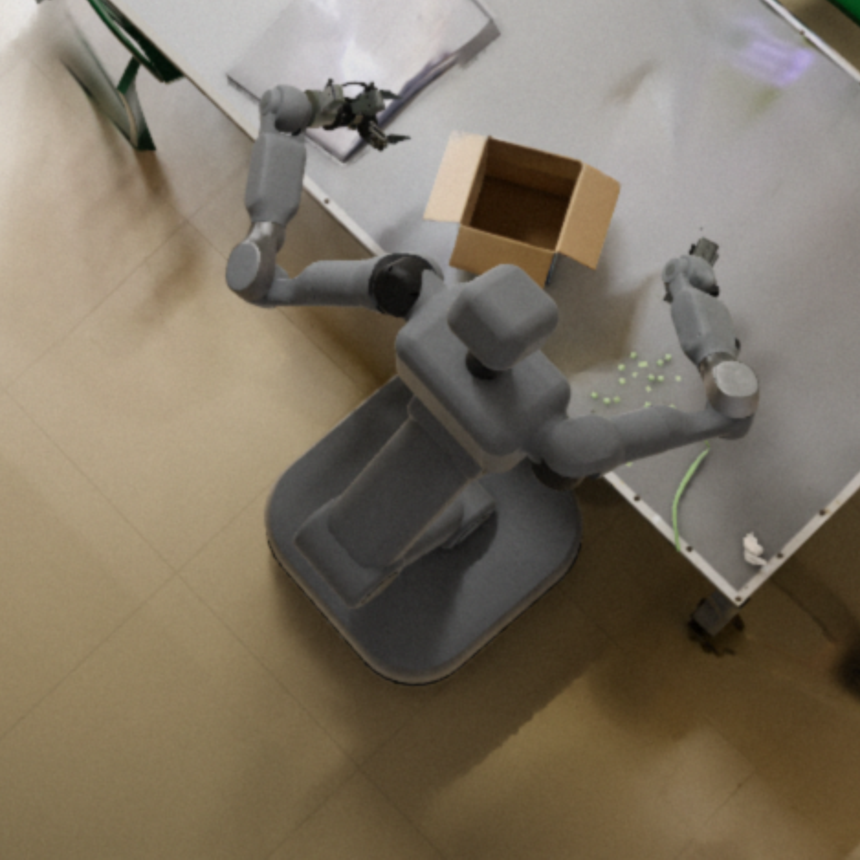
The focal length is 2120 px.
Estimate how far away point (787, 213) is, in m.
4.481
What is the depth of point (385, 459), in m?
4.194
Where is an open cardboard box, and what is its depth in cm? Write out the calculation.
Pixel: (554, 206)
Edge pixels: (432, 190), (604, 239)
Span in the image = √((604 - 432)² + (239 - 190)²) = 179 px
True span ≈ 36.3 cm
Distance from the camera = focal length · true span / span in the image = 2120 · 36.3 / 179 = 429.9 cm
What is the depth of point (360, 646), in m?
4.658
